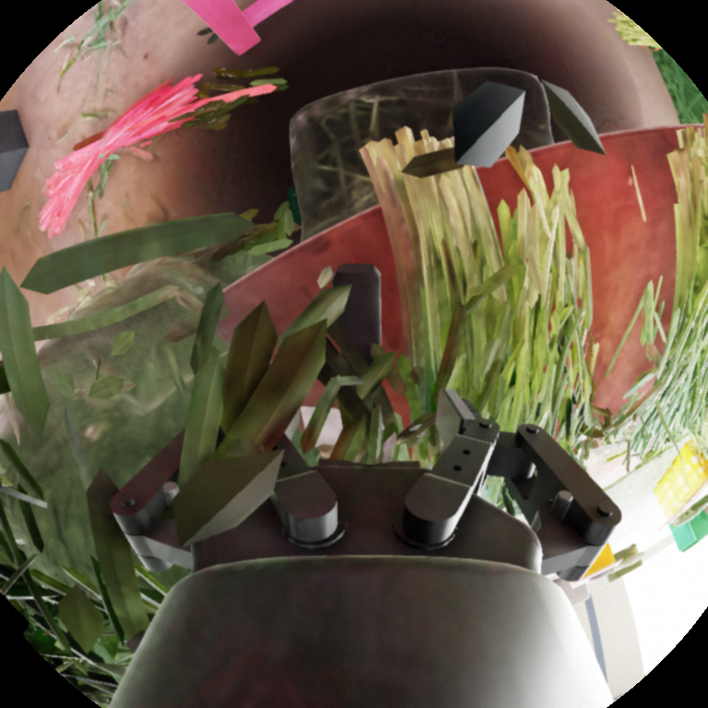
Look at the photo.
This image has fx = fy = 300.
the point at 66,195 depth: 31.8 cm
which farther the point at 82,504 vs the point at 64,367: the point at 64,367
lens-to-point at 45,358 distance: 15.7 cm
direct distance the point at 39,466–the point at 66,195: 54.8 cm
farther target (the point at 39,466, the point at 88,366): the point at 88,366
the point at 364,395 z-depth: 18.4 cm
